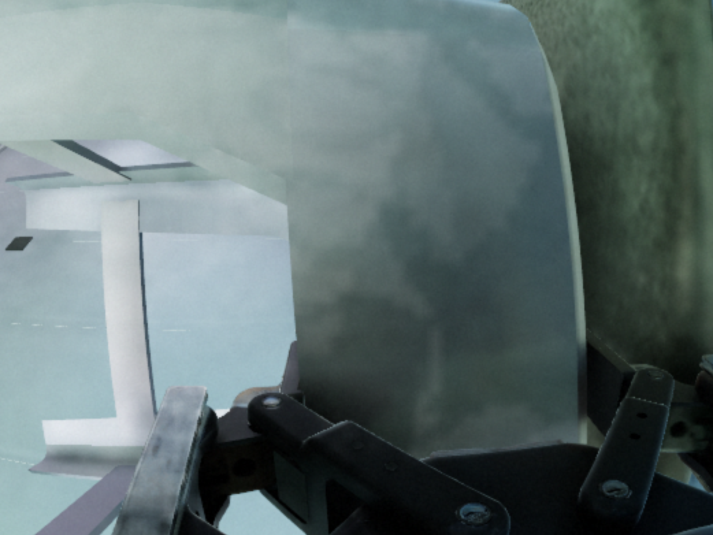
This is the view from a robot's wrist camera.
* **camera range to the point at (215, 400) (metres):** 1.124
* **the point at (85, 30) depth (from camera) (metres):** 0.113
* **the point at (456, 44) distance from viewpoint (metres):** 0.127
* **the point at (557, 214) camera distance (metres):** 0.130
